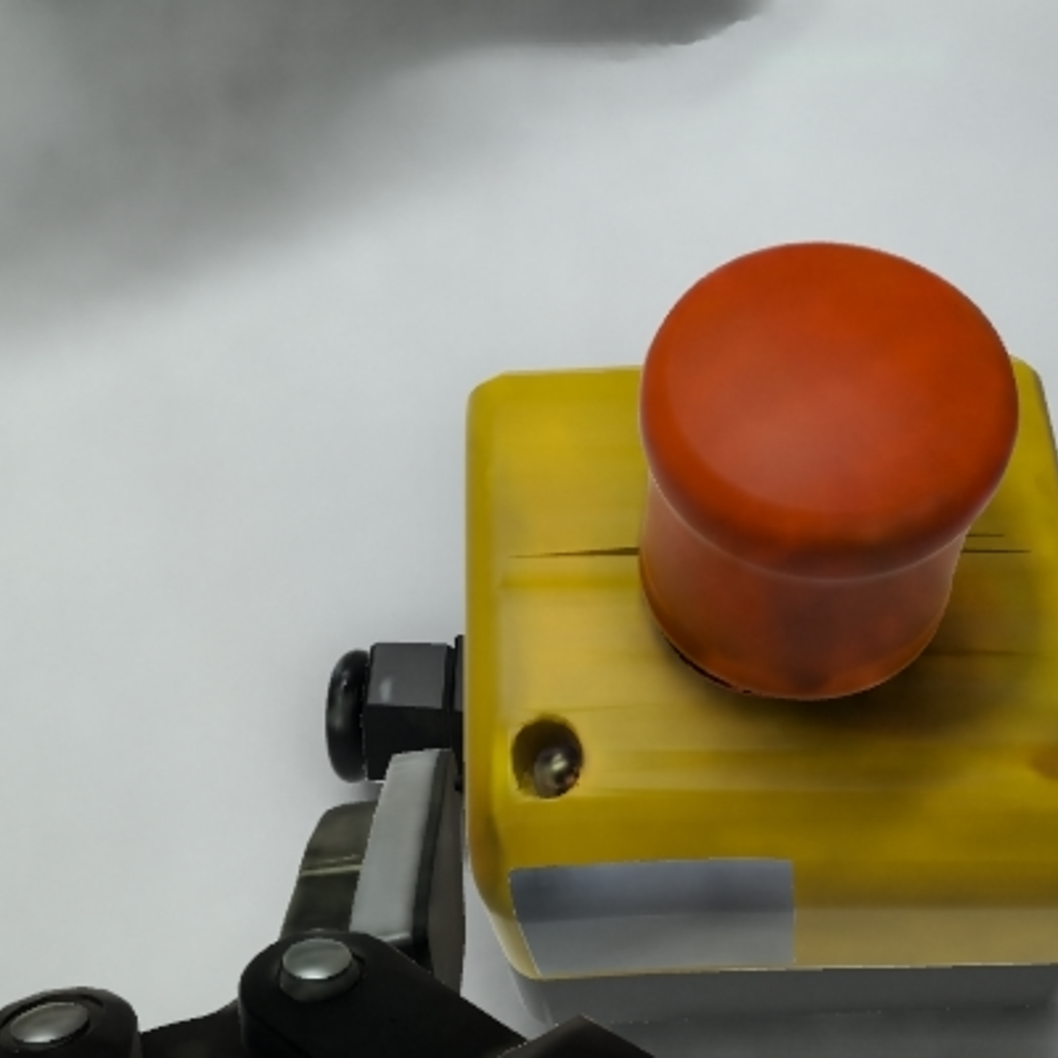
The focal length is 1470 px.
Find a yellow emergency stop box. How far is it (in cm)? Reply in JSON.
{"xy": [897, 731], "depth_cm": 16.5}
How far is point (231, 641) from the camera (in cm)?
24.3
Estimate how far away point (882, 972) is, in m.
0.193
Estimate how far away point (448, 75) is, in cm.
31.3
